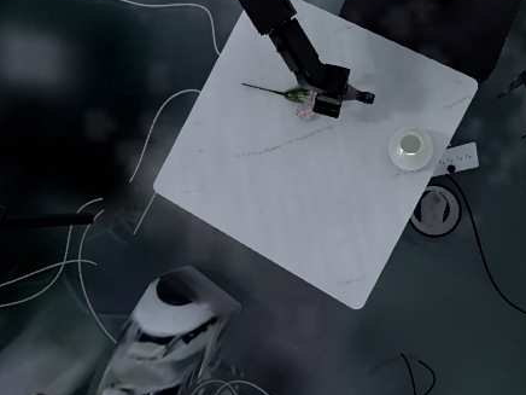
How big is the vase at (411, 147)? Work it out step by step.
Real size ≈ 10.7 cm
Edges: (395, 164), (425, 134)
Apparent size = √((425 - 395)² + (164 - 134)²) = 42 px
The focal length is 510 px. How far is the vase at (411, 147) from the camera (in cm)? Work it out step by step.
Distance = focal length × real size / apparent size = 510 × 10.7 / 42 = 129.9 cm
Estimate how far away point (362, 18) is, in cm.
190.9
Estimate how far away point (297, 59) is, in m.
1.099
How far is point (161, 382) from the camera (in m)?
1.819
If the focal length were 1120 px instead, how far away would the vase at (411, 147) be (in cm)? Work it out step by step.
Distance = focal length × real size / apparent size = 1120 × 10.7 / 42 = 285.3 cm
